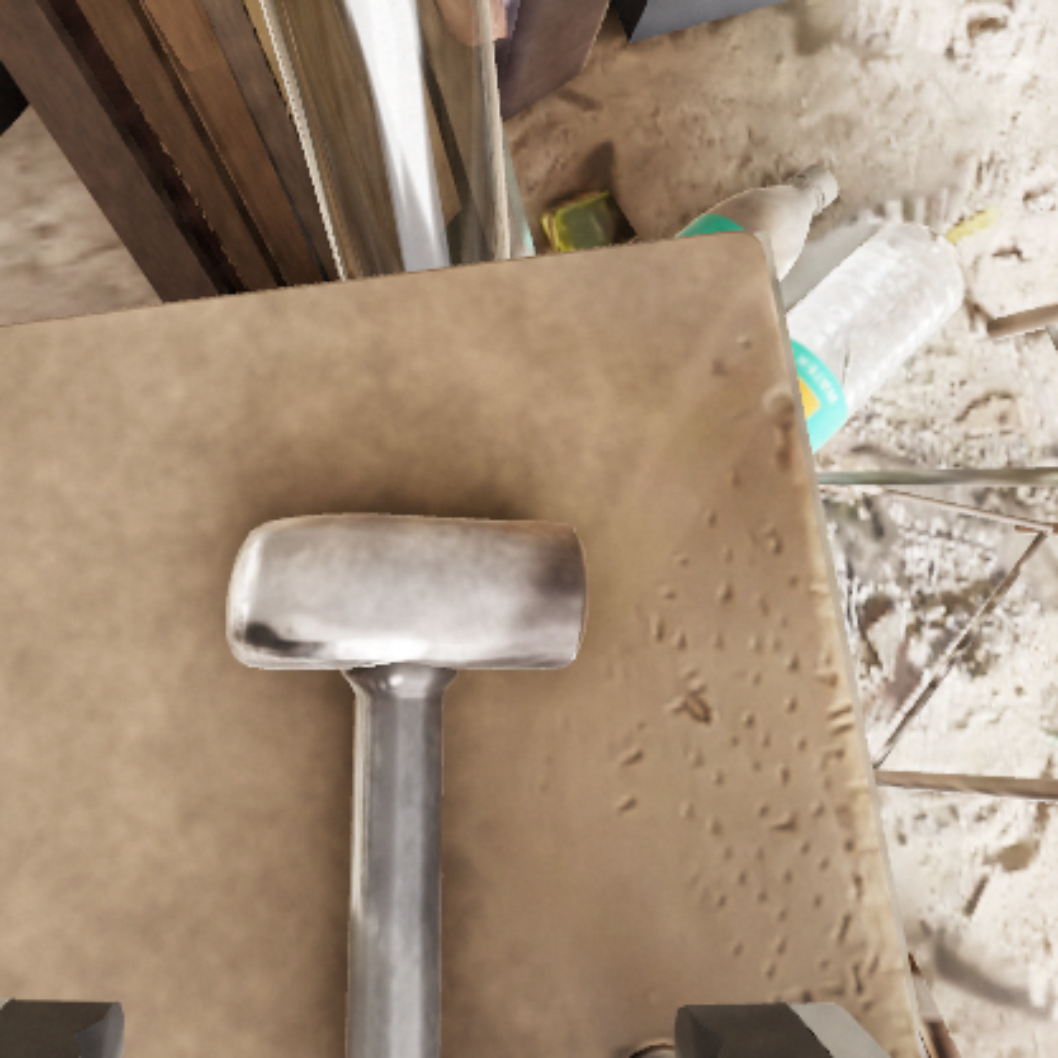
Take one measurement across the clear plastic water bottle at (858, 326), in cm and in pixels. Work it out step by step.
Actual size ≈ 7.1 cm
Edge pixels: (816, 284), (898, 365)
Size in pixels = √((898 − 816)² + (365 − 284)²) = 115 px
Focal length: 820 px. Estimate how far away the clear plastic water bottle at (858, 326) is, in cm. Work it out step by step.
Depth = focal length × actual size / size in pixels = 820 × 7.1 / 115 = 50.6 cm
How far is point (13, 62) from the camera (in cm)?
37.4
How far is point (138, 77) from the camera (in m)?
0.331
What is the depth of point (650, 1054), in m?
0.193
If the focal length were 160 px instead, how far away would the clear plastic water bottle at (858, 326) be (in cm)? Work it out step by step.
Depth = focal length × actual size / size in pixels = 160 × 7.1 / 115 = 9.9 cm
